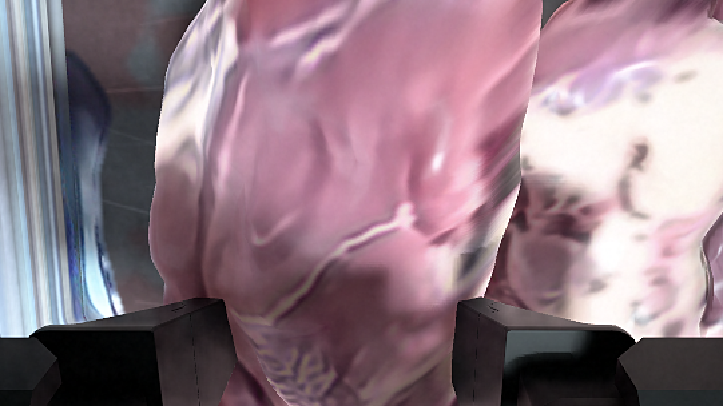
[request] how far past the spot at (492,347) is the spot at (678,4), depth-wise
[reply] 6.1 centimetres.
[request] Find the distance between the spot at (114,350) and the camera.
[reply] 14.7 centimetres.
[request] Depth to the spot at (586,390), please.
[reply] 14.0 centimetres.
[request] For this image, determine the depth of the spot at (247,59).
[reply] 17.7 centimetres.
